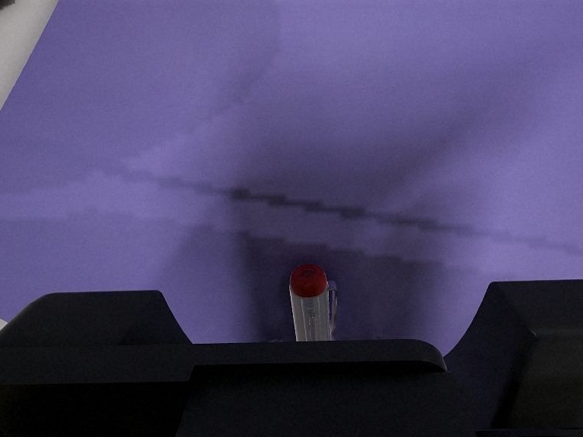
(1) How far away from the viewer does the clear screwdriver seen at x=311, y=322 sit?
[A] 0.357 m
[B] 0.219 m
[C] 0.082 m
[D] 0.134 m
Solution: [D] 0.134 m
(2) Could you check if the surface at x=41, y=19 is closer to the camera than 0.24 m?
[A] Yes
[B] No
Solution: [A] Yes
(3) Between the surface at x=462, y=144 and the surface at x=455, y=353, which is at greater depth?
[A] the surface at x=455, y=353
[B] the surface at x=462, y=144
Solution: [B] the surface at x=462, y=144
